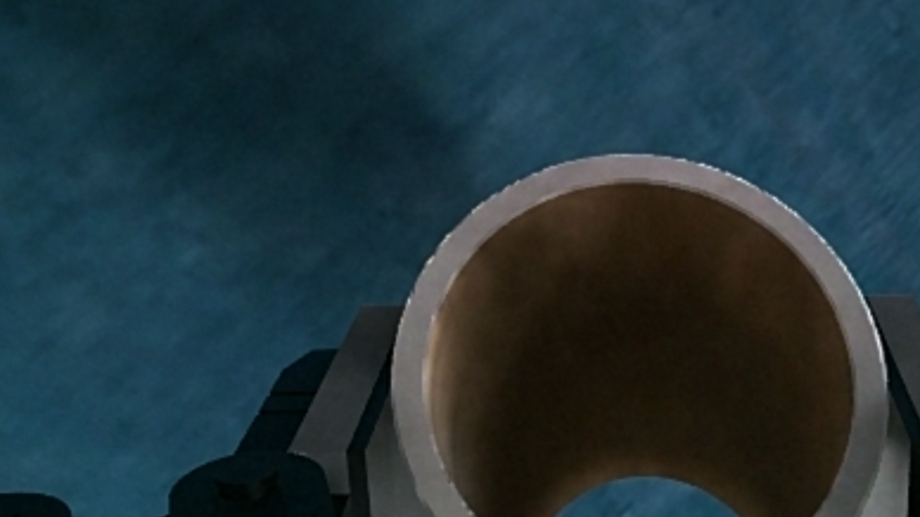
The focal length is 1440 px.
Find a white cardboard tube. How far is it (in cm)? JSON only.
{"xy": [674, 335], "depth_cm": 17.5}
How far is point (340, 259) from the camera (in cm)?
26.5
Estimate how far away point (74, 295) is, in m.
0.249
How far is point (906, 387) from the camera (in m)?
0.131
